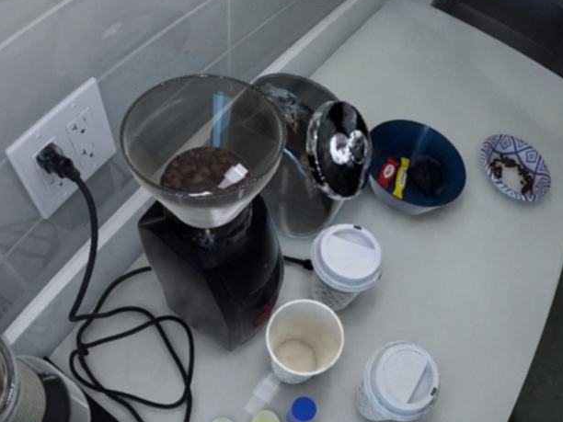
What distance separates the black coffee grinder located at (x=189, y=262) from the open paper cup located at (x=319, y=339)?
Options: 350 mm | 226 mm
226 mm
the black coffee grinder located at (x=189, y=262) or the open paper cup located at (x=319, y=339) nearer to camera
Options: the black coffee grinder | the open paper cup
the black coffee grinder
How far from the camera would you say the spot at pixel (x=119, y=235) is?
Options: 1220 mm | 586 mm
586 mm
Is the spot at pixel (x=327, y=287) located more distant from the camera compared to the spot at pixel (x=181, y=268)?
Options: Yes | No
Yes
